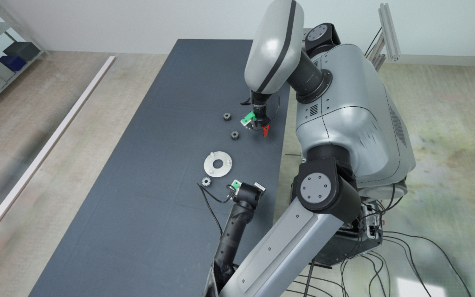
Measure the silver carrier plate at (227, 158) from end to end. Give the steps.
Physical size ≈ 13.8 cm
Edges: (204, 164), (232, 164)
Apparent size = 232 - 204 = 28 px
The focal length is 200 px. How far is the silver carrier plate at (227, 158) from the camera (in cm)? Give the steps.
Distance = focal length × physical size / apparent size = 200 × 13.8 / 28 = 98.6 cm
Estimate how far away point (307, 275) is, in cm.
145.0
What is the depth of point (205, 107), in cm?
117.5
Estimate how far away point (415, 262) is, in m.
1.41
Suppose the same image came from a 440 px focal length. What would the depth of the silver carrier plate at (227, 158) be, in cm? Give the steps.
Distance = focal length × physical size / apparent size = 440 × 13.8 / 28 = 216.9 cm
